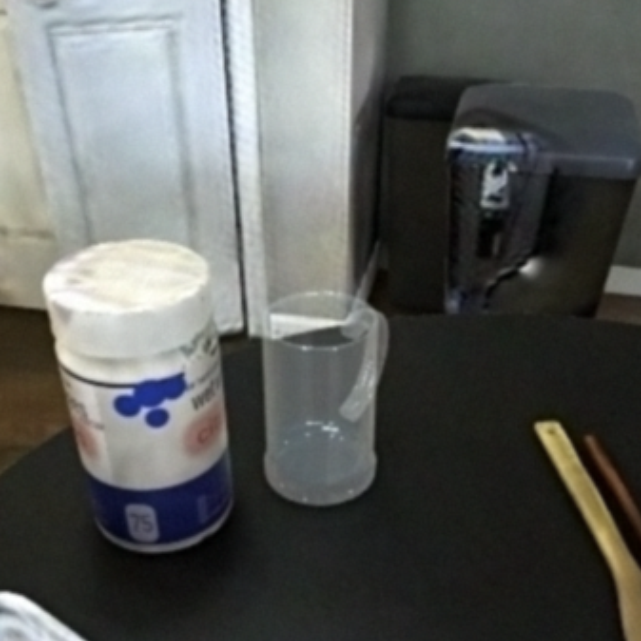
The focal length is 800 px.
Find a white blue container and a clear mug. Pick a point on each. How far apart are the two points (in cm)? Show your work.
White blue container: pixel (149, 419), depth ~ 53.0 cm
Clear mug: pixel (335, 369), depth ~ 57.4 cm
Offset across the image ~ 12.9 cm
Depth offset = 57.4 - 53.0 = 4.4 cm
Distance = sqrt(offset across the image**2 + depth offset**2) = sqrt(12.9**2 + 4.4**2) = 13.6 cm
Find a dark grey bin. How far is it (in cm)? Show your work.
Pixel: (541, 158)
Edges: (447, 197), (629, 204)
Size in pixels = sqrt((629 - 447)**2 + (204 - 197)**2) = 182 px
Real size ~ 37.0 cm
Depth = focal length * real size / size in pixels = 800 * 37.0 / 182 = 162.6 cm
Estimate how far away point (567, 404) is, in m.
0.765
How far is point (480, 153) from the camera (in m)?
1.617
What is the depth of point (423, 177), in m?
2.178
